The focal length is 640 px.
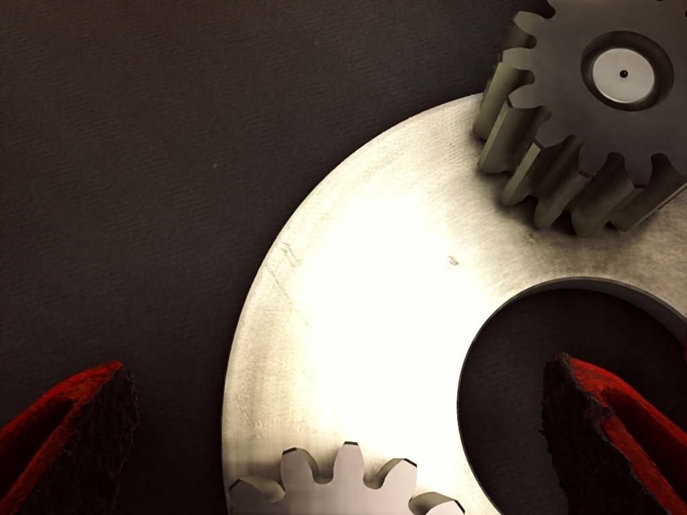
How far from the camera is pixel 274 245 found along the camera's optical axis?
12.7 cm

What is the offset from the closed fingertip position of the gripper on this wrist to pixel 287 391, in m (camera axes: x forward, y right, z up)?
(0.025, -0.009, -0.001)

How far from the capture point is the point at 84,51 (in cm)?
15.0

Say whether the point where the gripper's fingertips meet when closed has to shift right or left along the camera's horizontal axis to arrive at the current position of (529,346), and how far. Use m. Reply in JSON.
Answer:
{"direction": "right", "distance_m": 0.038}

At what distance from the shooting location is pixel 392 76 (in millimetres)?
148

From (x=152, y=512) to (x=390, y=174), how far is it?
0.08 metres

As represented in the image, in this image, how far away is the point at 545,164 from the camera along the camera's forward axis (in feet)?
0.37

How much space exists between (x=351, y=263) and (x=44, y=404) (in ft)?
0.20

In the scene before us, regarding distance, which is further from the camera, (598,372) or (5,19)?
(5,19)

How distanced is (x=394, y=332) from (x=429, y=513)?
0.132 feet

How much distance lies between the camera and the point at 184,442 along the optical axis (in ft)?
0.41

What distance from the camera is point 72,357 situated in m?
0.13

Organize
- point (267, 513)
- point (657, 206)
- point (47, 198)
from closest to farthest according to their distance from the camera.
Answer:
point (267, 513), point (657, 206), point (47, 198)

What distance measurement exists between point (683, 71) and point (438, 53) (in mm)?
56

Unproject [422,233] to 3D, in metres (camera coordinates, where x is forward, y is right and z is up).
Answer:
(0.128, 0.016, 0.005)

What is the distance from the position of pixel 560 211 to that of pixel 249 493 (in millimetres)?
72

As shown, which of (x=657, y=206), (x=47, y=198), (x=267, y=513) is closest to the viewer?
(x=267, y=513)

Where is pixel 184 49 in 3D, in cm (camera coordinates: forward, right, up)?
(15.0, -3.7, 4.8)

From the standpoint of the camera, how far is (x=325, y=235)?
0.419 ft

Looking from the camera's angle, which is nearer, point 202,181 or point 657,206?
point 657,206

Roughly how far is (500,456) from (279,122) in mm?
84

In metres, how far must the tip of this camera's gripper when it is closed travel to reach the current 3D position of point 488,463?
0.04

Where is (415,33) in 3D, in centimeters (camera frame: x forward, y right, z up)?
(15.1, 1.7, 5.3)

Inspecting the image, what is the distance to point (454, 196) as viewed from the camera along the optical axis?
130 mm

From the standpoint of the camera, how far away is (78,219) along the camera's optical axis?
138 millimetres

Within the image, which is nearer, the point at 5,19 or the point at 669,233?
the point at 669,233

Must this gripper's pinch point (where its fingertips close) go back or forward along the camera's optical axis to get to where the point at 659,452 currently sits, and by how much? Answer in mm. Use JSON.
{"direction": "back", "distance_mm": 19}
